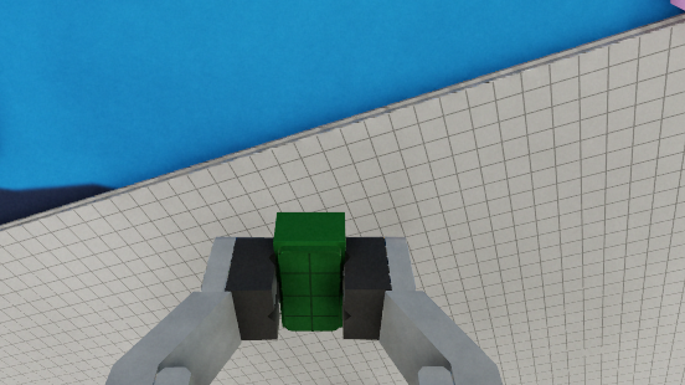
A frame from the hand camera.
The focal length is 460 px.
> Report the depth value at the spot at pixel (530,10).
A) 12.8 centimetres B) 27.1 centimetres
A)
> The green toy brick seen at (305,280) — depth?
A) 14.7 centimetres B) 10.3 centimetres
B)
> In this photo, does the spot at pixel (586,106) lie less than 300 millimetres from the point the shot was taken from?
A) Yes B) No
A)
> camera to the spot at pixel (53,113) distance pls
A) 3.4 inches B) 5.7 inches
B)
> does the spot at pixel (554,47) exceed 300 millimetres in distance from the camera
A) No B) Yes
A)
